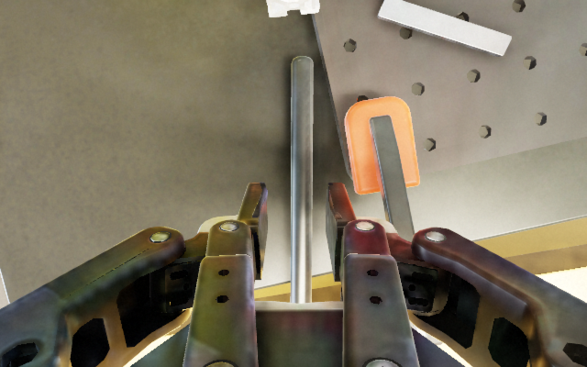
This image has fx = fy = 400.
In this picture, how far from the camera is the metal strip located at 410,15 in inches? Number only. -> 7
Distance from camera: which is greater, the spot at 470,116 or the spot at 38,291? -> spot at 470,116
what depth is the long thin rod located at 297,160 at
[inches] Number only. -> 7
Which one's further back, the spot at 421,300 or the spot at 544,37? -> spot at 544,37
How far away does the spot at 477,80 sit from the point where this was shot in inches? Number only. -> 7
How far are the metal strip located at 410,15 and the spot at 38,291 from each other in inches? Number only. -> 7
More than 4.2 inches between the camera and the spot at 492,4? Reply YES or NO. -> YES
